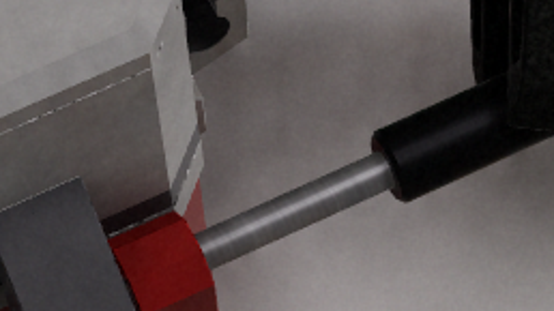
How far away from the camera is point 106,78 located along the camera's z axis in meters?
0.46

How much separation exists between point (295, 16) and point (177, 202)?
194 millimetres

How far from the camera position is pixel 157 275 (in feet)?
1.61

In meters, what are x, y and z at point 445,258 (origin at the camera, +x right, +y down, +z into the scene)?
(0.034, 0.021, 0.665)

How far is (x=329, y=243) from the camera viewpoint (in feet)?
2.19

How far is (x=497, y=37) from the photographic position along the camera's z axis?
513 millimetres

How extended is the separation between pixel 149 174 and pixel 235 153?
0.19 metres

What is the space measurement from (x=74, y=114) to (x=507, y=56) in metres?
0.08

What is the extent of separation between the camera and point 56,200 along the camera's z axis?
0.48m

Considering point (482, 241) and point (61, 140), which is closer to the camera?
point (61, 140)

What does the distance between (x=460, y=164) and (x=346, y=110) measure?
18.2 centimetres

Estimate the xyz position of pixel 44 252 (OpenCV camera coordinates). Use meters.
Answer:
(-0.034, 0.014, 0.482)

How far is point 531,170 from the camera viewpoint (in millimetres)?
674

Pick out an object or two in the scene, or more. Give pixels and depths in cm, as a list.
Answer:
- hinge rod (419,144): 49.9 cm

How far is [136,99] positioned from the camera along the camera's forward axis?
0.47 meters

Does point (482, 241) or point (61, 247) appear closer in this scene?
point (61, 247)

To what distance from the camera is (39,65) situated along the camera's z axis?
458mm
